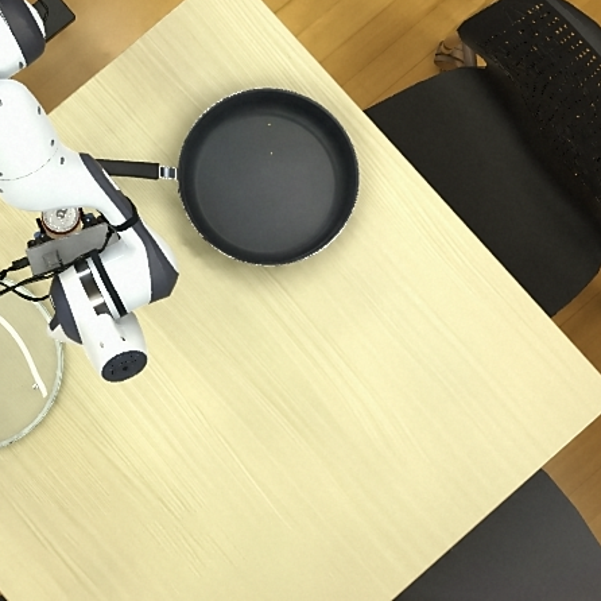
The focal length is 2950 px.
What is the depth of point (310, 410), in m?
4.489
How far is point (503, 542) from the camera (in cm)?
474.1
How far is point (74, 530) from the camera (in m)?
4.439
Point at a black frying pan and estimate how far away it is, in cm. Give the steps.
Position in the image: (291, 187)
Endpoints: (204, 111), (278, 265)
Size in pixels = sqrt((278 - 204)**2 + (265 - 111)**2) = 171 px
Real size ~ 26.1 cm
Distance = focal length * real size / size in pixels = 2950 * 26.1 / 171 = 450.3 cm
